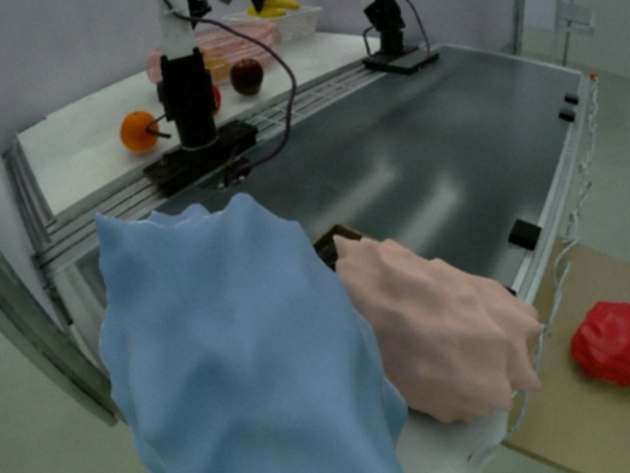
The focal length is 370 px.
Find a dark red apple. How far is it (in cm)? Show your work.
Pixel: (245, 76)
Edges: (246, 59), (246, 96)
Apparent size = 96 − 59 = 37 px
Real size ≈ 8.4 cm
Distance from the camera = focal length × real size ÷ apparent size = 370 × 8.4 ÷ 37 = 84.0 cm
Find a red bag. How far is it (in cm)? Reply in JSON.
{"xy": [600, 351], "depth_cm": 26.7}
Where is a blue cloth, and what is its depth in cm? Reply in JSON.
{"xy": [244, 285], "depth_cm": 12.7}
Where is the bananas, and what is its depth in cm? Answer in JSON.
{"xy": [250, 11], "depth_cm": 119.0}
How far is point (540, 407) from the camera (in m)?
0.27
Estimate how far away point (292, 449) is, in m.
0.10
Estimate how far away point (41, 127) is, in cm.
89.2
